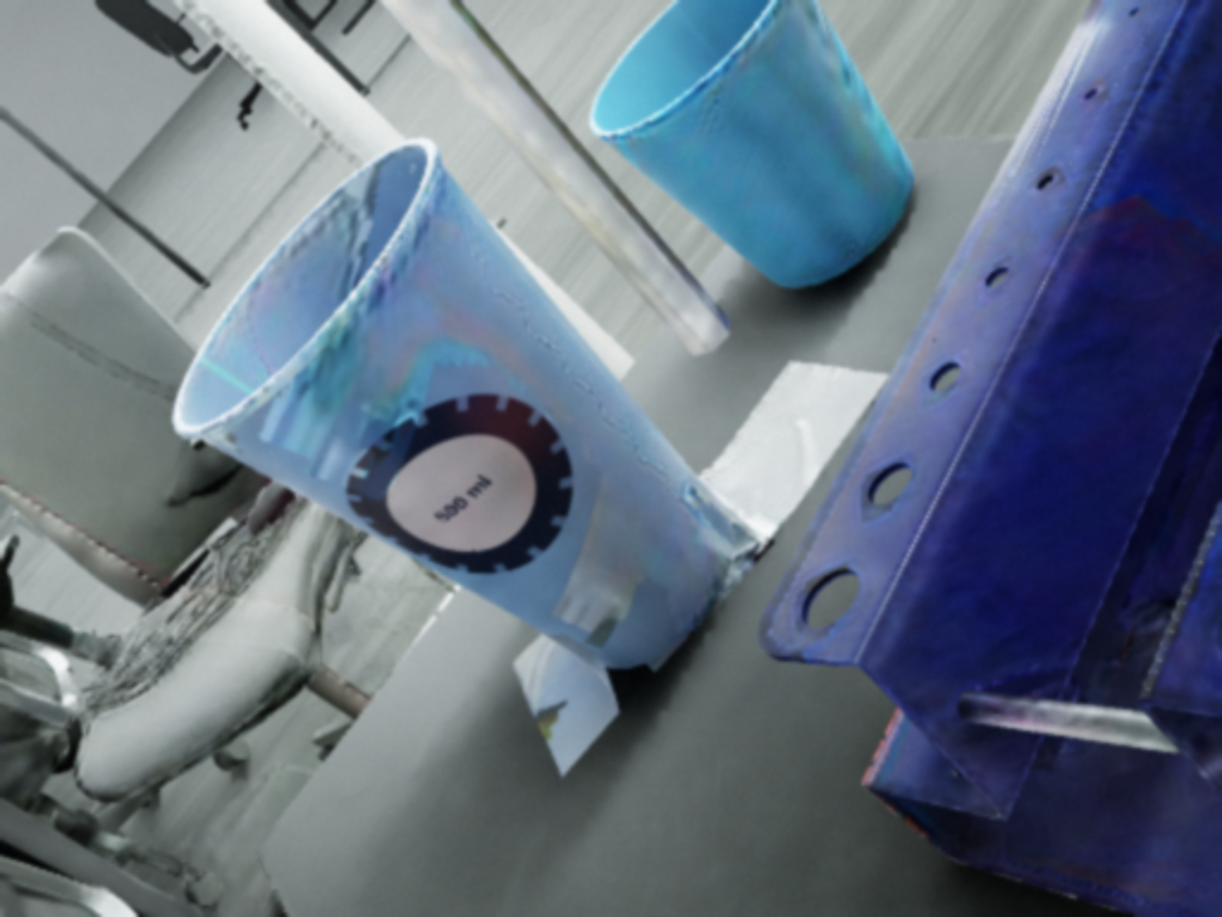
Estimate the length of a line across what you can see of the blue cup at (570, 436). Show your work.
Physical size: about 15.0 cm
Endpoints: (315, 209), (735, 584)
Apparent size = sqrt((735 - 315)^2 + (584 - 209)^2) = 563 px
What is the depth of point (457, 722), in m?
0.42
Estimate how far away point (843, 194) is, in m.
0.41
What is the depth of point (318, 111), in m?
0.75
